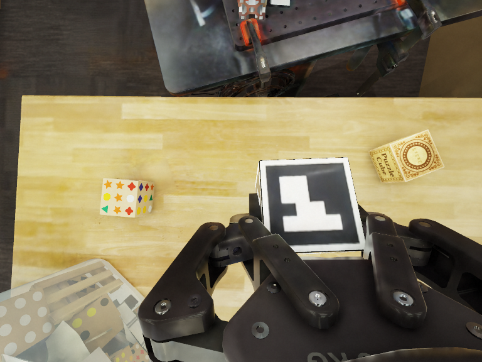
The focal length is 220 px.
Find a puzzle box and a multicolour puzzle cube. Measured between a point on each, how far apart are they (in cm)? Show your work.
Puzzle box: at (403, 165), depth ≈ 31.7 cm
Multicolour puzzle cube: at (137, 192), depth ≈ 34.1 cm
Offset in the image plane ≈ 39.1 cm
Depth offset = 34.1 - 31.7 = 2.4 cm
Total distance = sqrt(offset in the image plane^2 + depth offset^2) = sqrt(39.1^2 + 2.4^2) = 39.2 cm
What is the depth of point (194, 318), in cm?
6.9
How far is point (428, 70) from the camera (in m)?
1.048
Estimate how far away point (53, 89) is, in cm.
119.2
